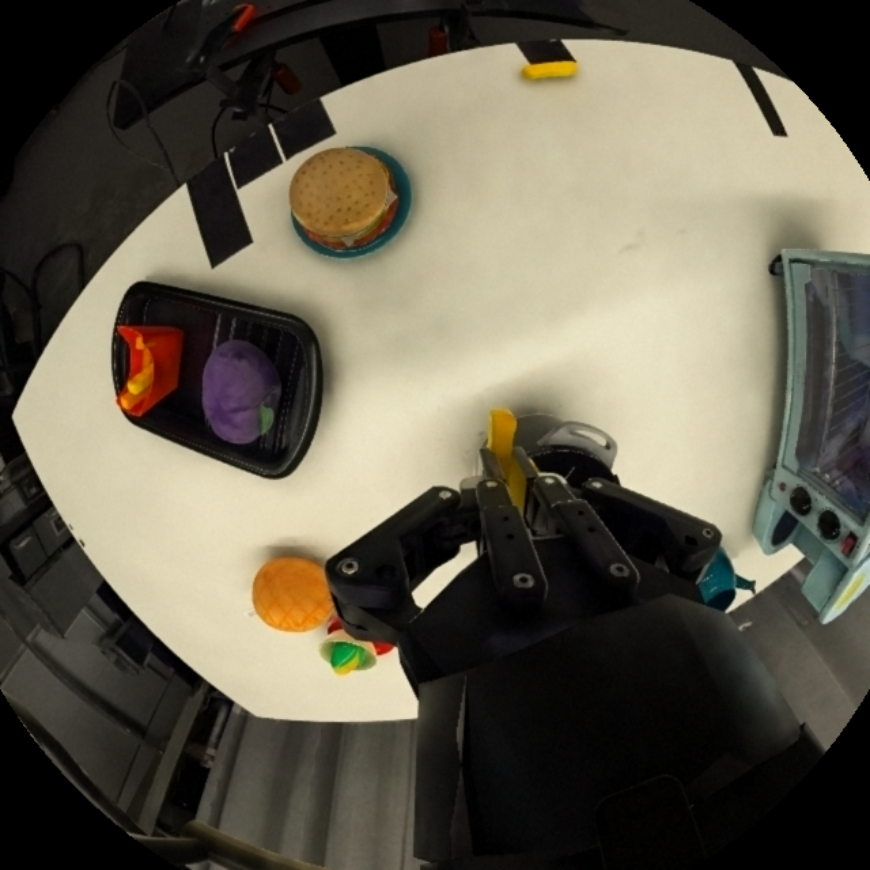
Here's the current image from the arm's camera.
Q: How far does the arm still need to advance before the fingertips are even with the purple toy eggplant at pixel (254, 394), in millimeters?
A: Approximately 79 mm.
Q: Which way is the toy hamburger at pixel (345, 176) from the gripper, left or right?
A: Should be left.
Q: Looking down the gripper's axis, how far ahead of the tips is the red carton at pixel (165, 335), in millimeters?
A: Still 97 mm.
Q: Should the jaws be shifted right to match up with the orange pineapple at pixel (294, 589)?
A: no
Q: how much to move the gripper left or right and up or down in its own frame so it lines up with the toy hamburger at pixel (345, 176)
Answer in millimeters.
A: It's 87 mm to the left and 168 mm up.
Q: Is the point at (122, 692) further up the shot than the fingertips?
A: No.
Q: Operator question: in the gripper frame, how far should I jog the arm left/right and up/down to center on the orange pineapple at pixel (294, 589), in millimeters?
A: The in-plane displacement from the gripper axis to the orange pineapple at pixel (294, 589) amounts to 176 mm to the left and 182 mm down.
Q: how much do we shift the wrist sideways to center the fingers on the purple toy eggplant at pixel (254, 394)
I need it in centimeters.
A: Something like 16.9 cm to the left.
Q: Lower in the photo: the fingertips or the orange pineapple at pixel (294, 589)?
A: In the photo, the orange pineapple at pixel (294, 589) appears lower than the fingertips.
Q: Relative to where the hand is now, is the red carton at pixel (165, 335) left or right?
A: Easy: left.
